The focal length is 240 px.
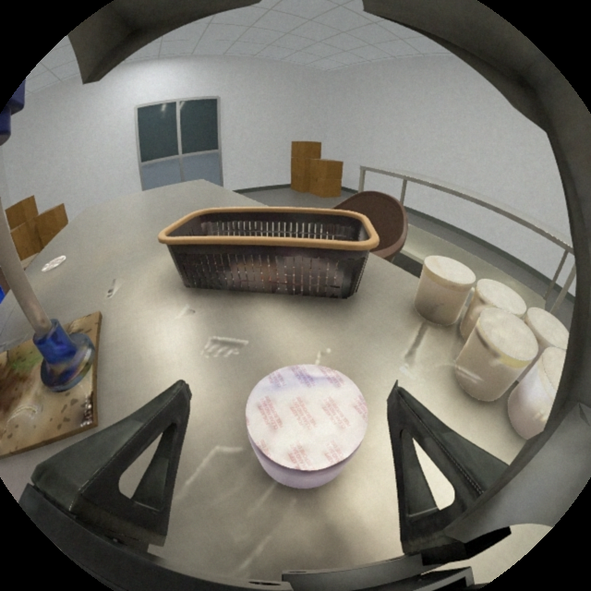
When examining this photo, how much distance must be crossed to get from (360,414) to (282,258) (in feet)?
0.612

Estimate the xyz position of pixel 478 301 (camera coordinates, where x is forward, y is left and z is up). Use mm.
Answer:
(194, -187, -6)

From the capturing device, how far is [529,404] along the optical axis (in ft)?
0.367

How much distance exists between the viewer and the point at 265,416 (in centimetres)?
10.6

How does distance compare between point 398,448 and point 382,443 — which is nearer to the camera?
point 398,448

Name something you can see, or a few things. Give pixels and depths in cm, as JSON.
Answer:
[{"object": "press", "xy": [66, 365], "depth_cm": 15.2}, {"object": "dark brown basket", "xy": [240, 256], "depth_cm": 26.1}, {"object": "sealed jar", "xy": [290, 404], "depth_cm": 11.2}, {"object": "cream jar", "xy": [475, 370], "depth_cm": 15.3}]

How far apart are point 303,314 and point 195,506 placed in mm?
210

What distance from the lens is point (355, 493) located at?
11.2cm

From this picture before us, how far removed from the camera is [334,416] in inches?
4.16

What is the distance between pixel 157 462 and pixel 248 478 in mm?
77

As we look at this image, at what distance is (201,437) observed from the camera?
14.3 cm

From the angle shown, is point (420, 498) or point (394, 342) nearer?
point (420, 498)

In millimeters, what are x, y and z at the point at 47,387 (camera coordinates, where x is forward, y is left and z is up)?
(132, 246, -91)

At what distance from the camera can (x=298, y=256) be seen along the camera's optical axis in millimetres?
253

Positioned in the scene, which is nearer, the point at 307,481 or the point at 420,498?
the point at 420,498

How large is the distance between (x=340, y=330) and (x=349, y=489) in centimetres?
15.4

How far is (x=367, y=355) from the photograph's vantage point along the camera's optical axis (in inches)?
8.34

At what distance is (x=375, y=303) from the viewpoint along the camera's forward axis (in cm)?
27.9
